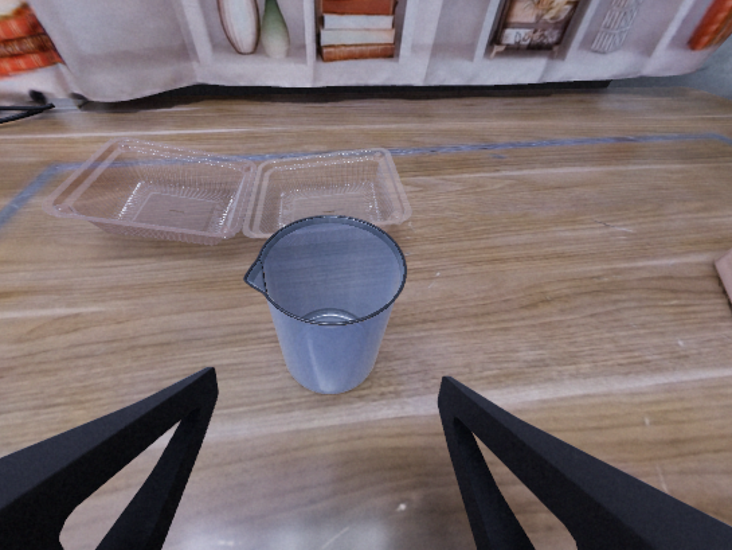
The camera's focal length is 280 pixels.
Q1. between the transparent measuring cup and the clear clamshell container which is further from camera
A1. the clear clamshell container

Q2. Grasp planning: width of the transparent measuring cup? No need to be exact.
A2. approximately 7 centimetres

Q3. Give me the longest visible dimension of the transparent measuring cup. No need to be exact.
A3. approximately 10 centimetres

